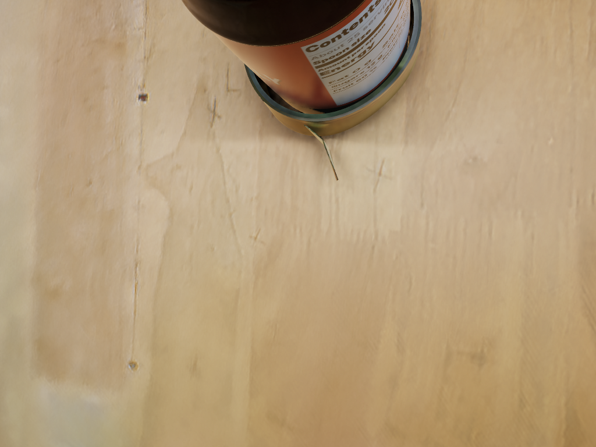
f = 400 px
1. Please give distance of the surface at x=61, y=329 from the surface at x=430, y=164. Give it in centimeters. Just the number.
24.3
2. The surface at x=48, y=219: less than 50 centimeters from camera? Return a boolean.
True
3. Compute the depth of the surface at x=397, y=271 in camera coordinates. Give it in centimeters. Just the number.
19.9
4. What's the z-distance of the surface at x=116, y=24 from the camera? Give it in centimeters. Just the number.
23.9
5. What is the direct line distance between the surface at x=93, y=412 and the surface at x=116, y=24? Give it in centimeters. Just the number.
23.7
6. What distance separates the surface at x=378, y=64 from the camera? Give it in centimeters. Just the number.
15.3
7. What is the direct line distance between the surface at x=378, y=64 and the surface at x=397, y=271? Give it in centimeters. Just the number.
9.8
